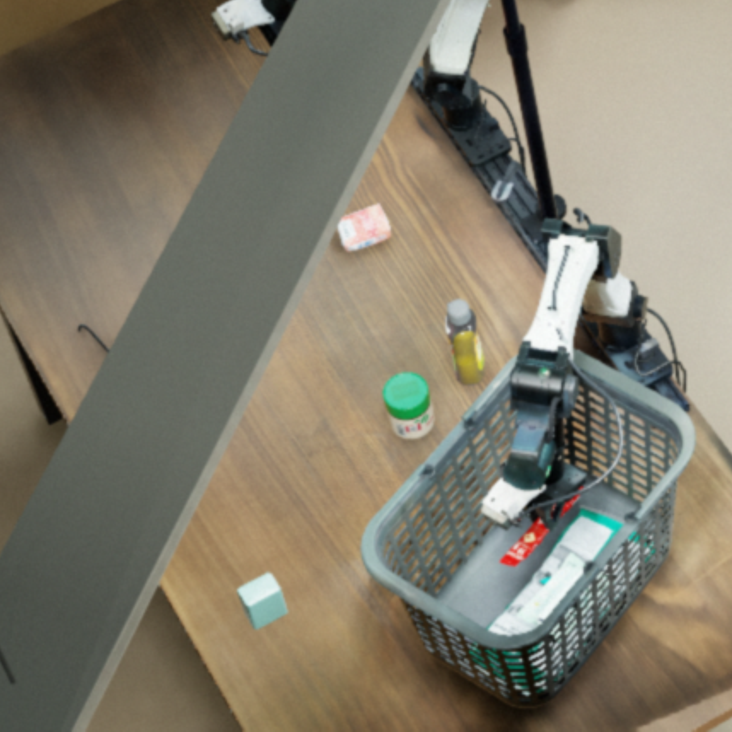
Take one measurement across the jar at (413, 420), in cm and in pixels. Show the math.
Physical span ≈ 6.4 cm
Edges: (390, 427), (433, 415)
Apparent span = √((433 − 390)² + (427 − 415)²) = 45 px
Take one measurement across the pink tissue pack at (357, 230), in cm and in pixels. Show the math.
Physical span ≈ 7.6 cm
Edges: (340, 237), (387, 219)
Apparent span = √((387 − 340)² + (237 − 219)²) = 50 px
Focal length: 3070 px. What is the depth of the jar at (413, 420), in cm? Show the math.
Depth = focal length × physical span / apparent span = 3070 × 6.4 / 45 = 436.6 cm
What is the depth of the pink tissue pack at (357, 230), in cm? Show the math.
Depth = focal length × physical span / apparent span = 3070 × 7.6 / 50 = 466.6 cm
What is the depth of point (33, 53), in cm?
506.7
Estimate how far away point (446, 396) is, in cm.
455.2
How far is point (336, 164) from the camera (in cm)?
233.9
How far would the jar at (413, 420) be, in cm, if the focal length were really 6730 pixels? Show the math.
Depth = focal length × physical span / apparent span = 6730 × 6.4 / 45 = 957.2 cm
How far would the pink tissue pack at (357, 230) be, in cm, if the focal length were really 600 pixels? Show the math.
Depth = focal length × physical span / apparent span = 600 × 7.6 / 50 = 91.2 cm
